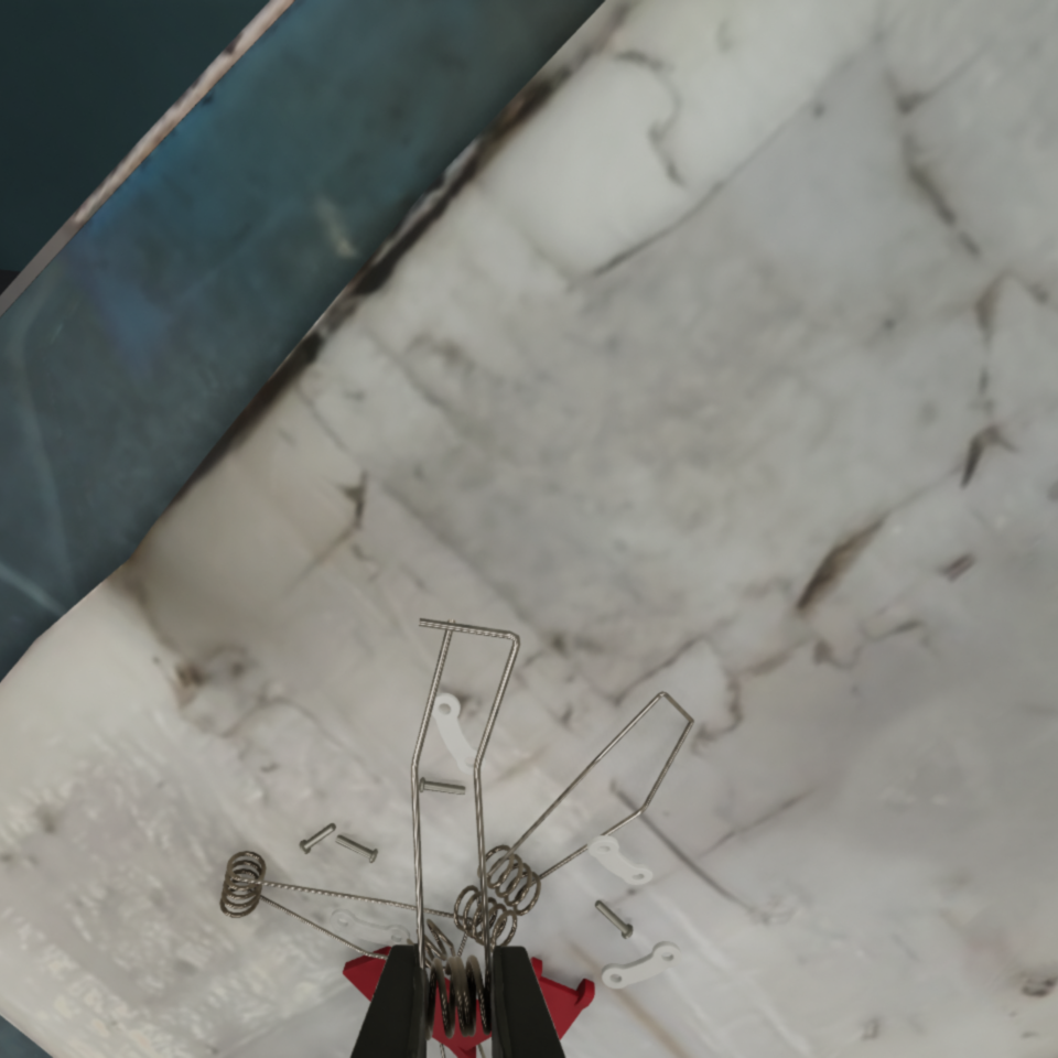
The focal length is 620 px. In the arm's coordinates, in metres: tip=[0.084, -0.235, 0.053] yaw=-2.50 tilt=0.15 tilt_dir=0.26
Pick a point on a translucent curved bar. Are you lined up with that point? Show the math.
Translucent curved bar: at (362, 930)
Where the gripper would land: (491, 755)
Error right in the picture ~ -0.033 m
Error up in the picture ~ -0.056 m
Picture right, in the arm's axes = (cos(yaw), sin(yaw)) = (cos(-2.50), sin(-2.50)) = (-0.801, -0.598)
Picture up, in the arm's axes = (-sin(yaw), cos(yaw)) = (0.598, -0.801)
Move = error right * picture right + error up * picture up = -0.033 * (-0.801, -0.598) + (-0.056) * (0.598, -0.801) = (-0.007, 0.065) m
Goal = tip + move = (0.084, -0.235) + (-0.007, 0.065) = (0.077, -0.170) m
Distance to move = sqrt((-0.007)**2 + 0.065**2) = 0.065 m
Lined up (within 0.02 m)? 0.065 >= 0.02, so no
